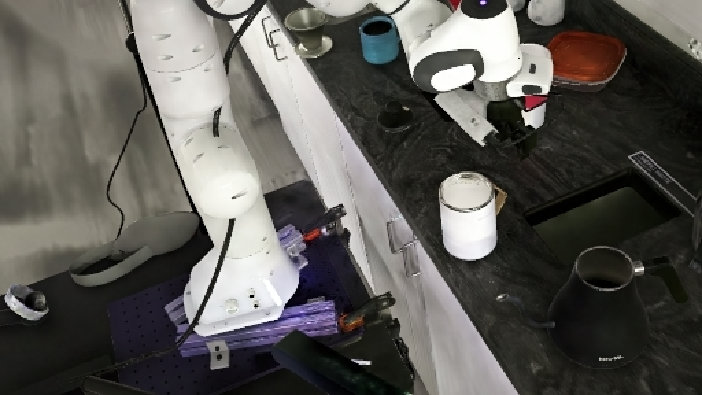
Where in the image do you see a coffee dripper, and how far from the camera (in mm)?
(309,34), 1774 mm

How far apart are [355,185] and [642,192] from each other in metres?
0.751

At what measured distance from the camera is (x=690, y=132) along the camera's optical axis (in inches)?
56.13

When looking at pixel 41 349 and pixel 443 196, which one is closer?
pixel 443 196

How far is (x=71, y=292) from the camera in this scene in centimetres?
156.5

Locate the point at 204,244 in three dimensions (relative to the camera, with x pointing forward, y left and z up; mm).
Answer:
(1602, 317, -103)

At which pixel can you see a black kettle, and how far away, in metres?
(588, 325), 1.067 metres

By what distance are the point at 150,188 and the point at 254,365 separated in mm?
1700

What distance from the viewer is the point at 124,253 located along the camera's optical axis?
5.223ft

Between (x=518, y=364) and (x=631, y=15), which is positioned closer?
(x=518, y=364)

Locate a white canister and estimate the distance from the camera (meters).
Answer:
(473,192), 1.290 meters

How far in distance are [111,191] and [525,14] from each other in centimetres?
182.5

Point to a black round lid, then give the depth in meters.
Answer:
(395,124), 1.554 meters

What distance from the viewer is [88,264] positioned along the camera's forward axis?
1600 mm

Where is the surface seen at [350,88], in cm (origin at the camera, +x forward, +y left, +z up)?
(170.1, 0.2, 25.1)

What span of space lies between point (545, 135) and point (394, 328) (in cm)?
49.2

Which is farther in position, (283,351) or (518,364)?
(518,364)

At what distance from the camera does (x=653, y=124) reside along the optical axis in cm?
145.8

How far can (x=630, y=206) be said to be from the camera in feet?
5.439

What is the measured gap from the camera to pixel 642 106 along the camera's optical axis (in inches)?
59.03

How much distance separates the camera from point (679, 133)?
56.22 inches
